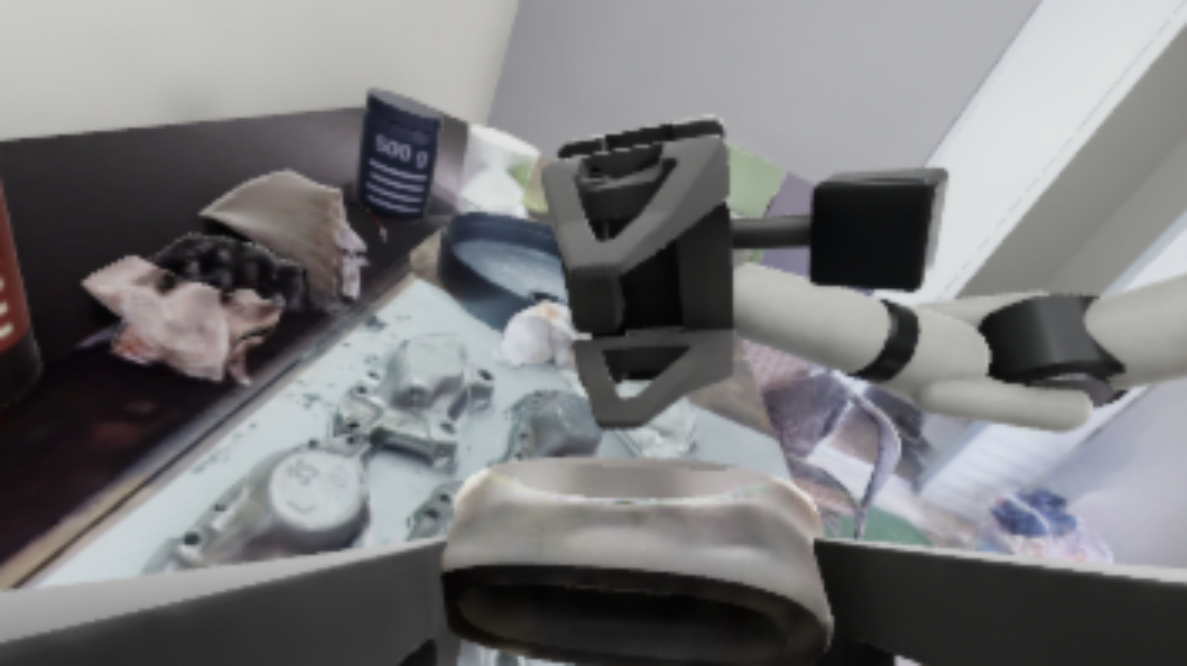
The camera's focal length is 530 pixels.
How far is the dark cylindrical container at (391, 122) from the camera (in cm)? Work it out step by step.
True span ~ 13.6 cm
Opposite edges: (387, 217), (407, 97)
Apparent span = sqrt((407 - 387)**2 + (217 - 97)**2) = 122 px
Depth = focal length * true span / apparent span = 530 * 13.6 / 122 = 59.1 cm
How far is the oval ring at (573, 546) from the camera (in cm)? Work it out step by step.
True span ~ 4.1 cm
Opposite edges: (441, 568), (817, 568)
Apparent span = 817 - 441 = 376 px
Depth = focal length * true span / apparent span = 530 * 4.1 / 376 = 5.8 cm
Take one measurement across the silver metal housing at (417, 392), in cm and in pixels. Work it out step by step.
True span ~ 9.9 cm
Opposite edges: (360, 379), (490, 410)
Apparent span = sqrt((490 - 360)**2 + (410 - 379)**2) = 134 px
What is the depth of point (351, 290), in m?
0.473
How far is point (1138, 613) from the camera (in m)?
0.030
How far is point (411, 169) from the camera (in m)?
0.614
